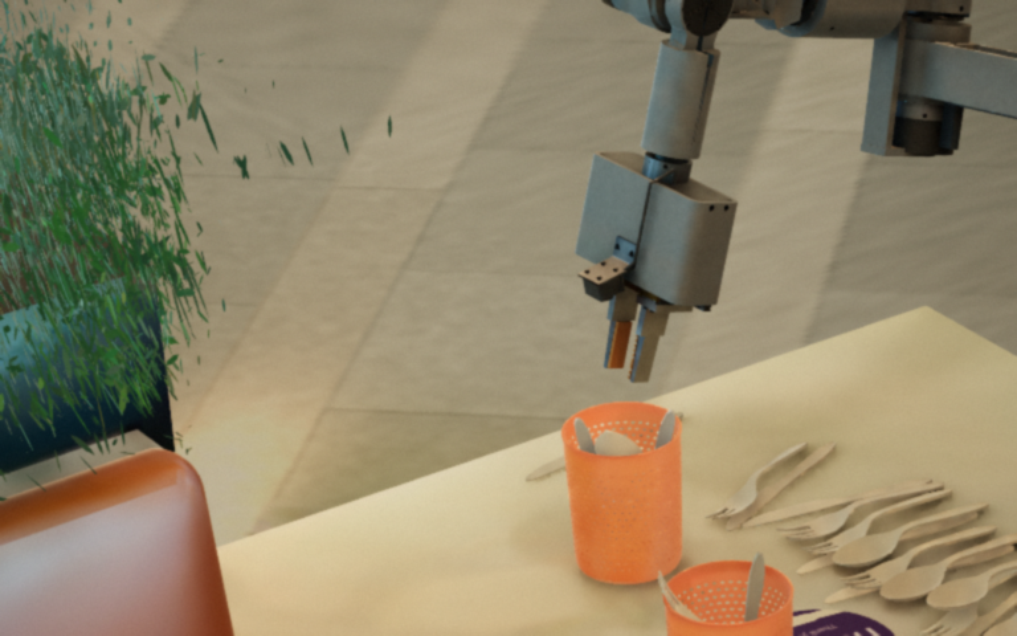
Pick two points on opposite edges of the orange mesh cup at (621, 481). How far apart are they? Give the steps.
Physical size ≈ 13.7 cm
Endpoints: (621, 401), (621, 584)
Apparent size = 584 - 401 = 183 px
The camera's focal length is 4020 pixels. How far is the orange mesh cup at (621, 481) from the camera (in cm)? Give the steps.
Distance from the camera = focal length · physical size / apparent size = 4020 · 13.7 / 183 = 301.0 cm
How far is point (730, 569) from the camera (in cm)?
276.9
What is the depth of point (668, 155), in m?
3.082
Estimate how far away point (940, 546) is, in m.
2.971
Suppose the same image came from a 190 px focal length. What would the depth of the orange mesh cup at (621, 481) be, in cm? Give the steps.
Distance from the camera = focal length · physical size / apparent size = 190 · 13.7 / 183 = 14.2 cm
